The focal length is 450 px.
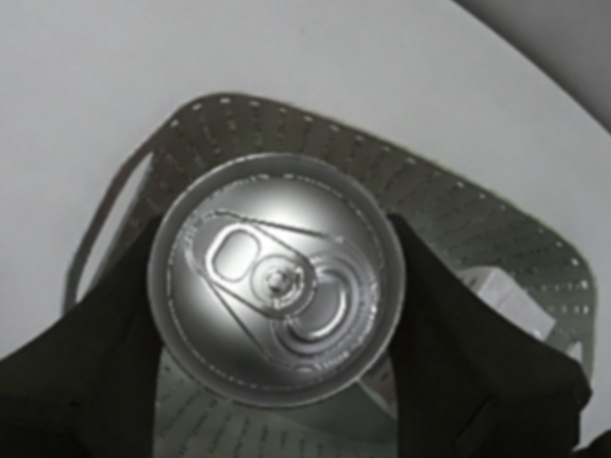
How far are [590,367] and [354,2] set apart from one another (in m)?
0.26

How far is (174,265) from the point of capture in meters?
0.09

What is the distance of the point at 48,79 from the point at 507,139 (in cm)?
31.5

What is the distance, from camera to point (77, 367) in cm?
6.5

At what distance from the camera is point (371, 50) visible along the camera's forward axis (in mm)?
277

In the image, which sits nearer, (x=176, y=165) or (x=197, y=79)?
(x=176, y=165)

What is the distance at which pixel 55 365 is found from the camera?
6.5 centimetres

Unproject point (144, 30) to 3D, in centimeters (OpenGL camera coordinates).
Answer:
(-10.8, 13.3, -26.8)

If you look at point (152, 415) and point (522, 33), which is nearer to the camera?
point (152, 415)

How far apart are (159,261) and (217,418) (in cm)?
15.4

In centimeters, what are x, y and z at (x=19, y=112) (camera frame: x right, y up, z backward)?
(-19.5, 7.5, -25.4)

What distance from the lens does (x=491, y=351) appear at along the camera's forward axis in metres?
0.07

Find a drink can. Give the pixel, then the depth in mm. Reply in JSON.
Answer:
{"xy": [263, 327], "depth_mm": 92}

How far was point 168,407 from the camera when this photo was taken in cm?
19.9

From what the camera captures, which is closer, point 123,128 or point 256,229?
point 256,229

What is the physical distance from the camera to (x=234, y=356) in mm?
92

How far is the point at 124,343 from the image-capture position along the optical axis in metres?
0.08

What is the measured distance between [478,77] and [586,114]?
0.310 ft
